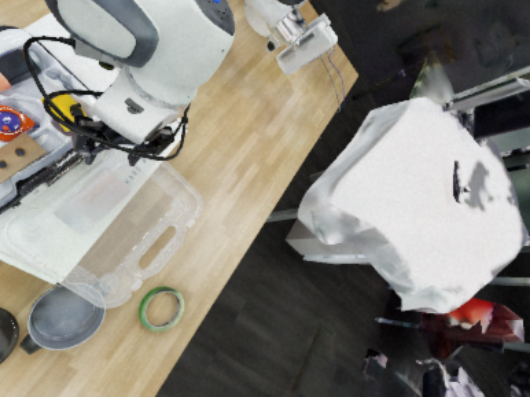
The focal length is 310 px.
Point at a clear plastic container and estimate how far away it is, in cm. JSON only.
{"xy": [99, 263], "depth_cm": 60.0}
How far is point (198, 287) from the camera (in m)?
0.829
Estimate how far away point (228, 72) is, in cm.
98.9
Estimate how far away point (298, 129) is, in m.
1.152
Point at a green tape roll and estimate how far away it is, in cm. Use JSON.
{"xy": [180, 312], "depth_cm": 76.5}
